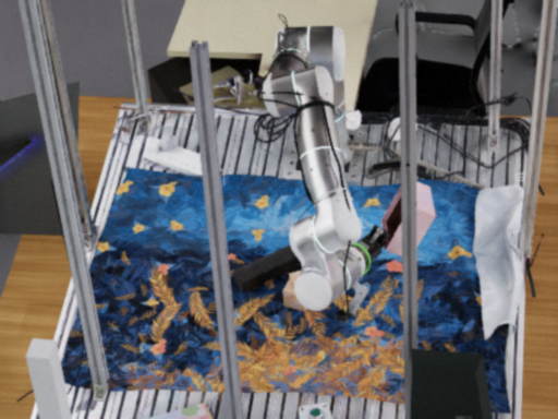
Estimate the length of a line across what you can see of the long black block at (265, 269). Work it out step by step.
Real size ~ 6.0 cm
Edges: (261, 258), (270, 279)
Size in pixels = sqrt((270 - 261)**2 + (279 - 258)**2) = 23 px
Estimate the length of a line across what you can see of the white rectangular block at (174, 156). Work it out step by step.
Real size ~ 10.1 cm
Edges: (171, 172), (178, 139)
Size in pixels = sqrt((178 - 171)**2 + (172 - 139)**2) = 34 px
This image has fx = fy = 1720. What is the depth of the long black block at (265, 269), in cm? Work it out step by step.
Depth = focal length * real size / size in pixels = 1720 * 6.0 / 23 = 448.7 cm
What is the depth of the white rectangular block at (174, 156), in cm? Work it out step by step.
Depth = focal length * real size / size in pixels = 1720 * 10.1 / 34 = 510.9 cm
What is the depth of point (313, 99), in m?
4.181
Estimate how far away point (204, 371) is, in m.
4.336
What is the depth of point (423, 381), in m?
3.888
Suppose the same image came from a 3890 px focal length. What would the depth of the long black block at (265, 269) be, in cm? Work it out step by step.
Depth = focal length * real size / size in pixels = 3890 * 6.0 / 23 = 1014.8 cm
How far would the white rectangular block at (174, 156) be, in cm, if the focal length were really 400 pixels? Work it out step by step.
Depth = focal length * real size / size in pixels = 400 * 10.1 / 34 = 118.8 cm
